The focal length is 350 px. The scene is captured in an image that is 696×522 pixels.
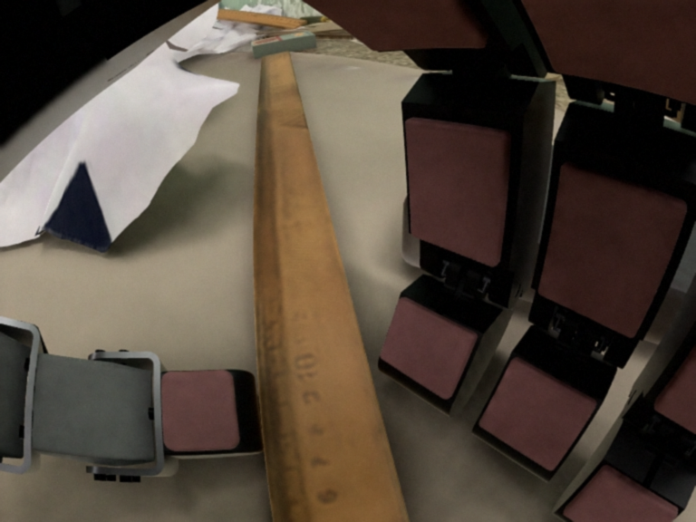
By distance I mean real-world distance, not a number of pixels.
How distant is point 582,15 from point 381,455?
0.099 meters

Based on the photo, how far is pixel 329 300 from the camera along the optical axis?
0.122m

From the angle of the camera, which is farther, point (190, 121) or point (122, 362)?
point (190, 121)

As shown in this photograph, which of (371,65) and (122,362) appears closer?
(122,362)

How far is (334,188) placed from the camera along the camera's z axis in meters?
0.177

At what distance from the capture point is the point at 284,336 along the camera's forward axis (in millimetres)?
114

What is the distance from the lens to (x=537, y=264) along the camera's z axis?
67mm

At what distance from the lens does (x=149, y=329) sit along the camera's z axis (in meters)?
0.129

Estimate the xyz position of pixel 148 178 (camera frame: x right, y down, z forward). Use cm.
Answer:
(-9.6, -4.0, 14.8)

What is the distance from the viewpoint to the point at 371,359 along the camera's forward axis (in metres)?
0.113

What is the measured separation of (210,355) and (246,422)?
40 millimetres

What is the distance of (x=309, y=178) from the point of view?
6.89 inches

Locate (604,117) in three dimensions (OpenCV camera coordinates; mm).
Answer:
(46, -25, 48)

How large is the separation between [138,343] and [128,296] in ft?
0.098

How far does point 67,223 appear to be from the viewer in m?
0.168

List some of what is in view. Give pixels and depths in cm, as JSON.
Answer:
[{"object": "small matchbox", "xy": [302, 43], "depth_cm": 39.9}, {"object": "long wooden ruler", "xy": [342, 440], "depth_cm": 8.9}]

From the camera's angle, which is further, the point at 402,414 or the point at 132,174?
the point at 132,174

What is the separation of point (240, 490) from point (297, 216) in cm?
11.2
